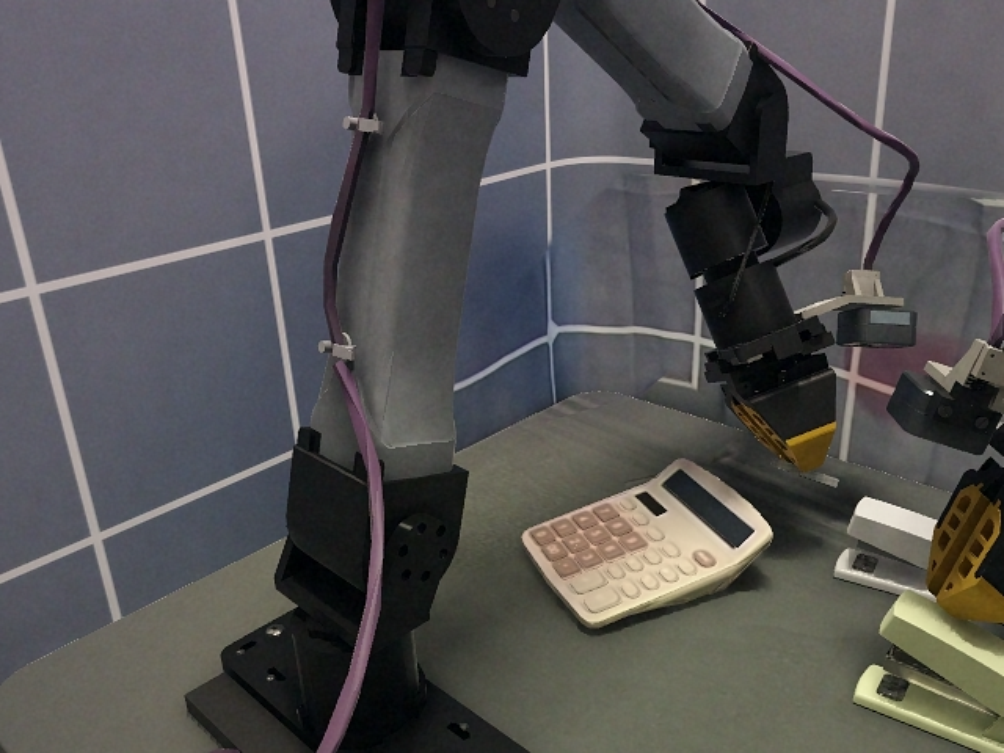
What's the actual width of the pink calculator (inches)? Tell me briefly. Probably around 5.8 in.
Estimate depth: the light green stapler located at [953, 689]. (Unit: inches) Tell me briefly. Maybe 18.4 in.
